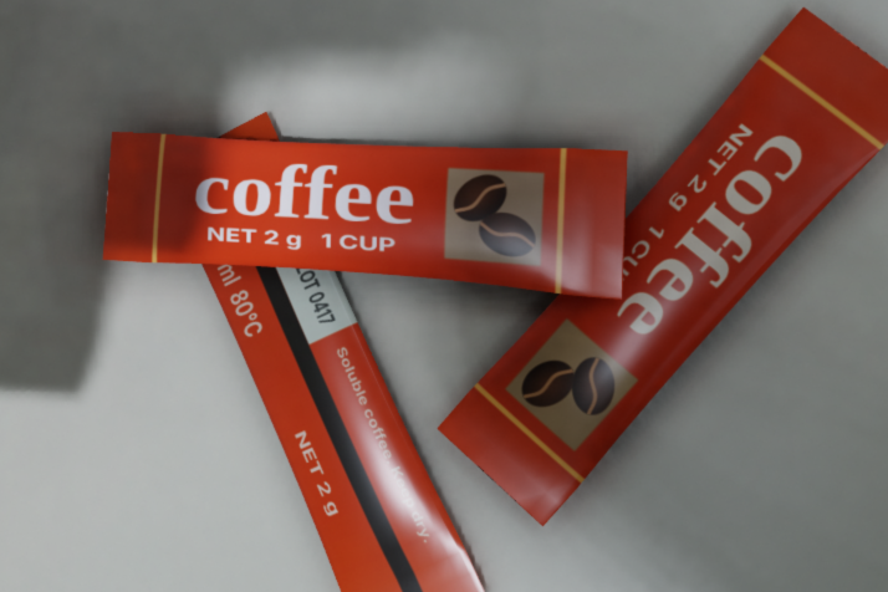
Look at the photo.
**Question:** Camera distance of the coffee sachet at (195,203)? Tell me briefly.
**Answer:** From the viewpoint of this photo, the coffee sachet at (195,203) is 23.1 centimeters away.

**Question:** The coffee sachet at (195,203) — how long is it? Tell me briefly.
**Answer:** The length of the coffee sachet at (195,203) is about 9.7 centimeters.

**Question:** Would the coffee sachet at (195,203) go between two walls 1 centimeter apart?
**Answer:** No

